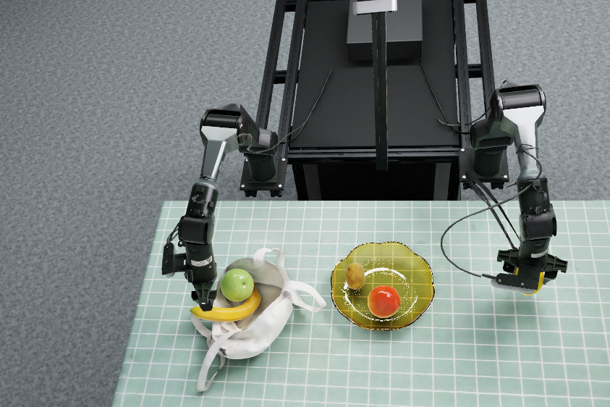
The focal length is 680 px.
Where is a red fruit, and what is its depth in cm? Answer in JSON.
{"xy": [389, 303], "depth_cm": 155.0}
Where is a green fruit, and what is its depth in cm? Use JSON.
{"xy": [241, 290], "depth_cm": 161.6}
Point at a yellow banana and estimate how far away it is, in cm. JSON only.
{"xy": [217, 316], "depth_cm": 160.1}
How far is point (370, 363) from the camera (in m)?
1.55
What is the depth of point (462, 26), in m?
2.13
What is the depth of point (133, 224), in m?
2.84
